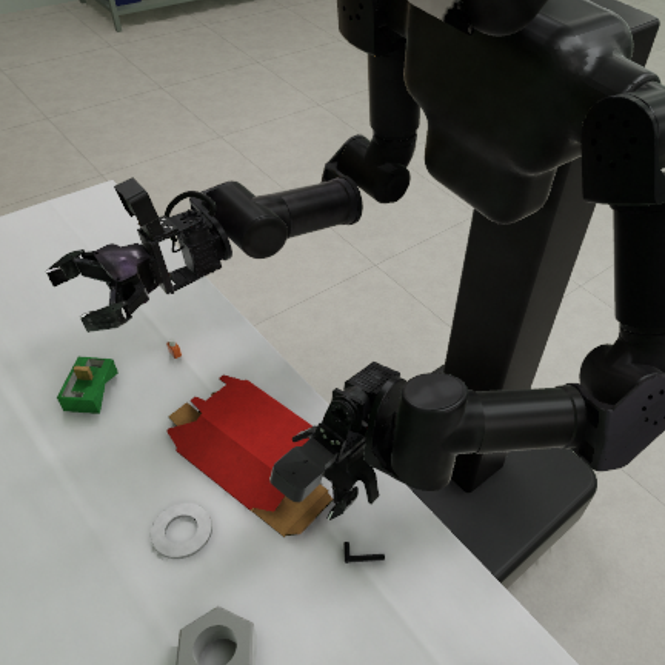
Input: What's the biggest dimension of the green notched block at (77,384)?
Options: 1.8 in | 3.7 in | 0.9 in
Output: 3.7 in
Input: What's the washer's width?
Options: 2.3 in | 3.3 in | 4.6 in | 1.7 in
Output: 3.3 in
Input: How wide does the green notched block at (77,384) measure?
Options: 11.4 in | 5.4 in | 23.8 in | 2.6 in
Output: 2.6 in
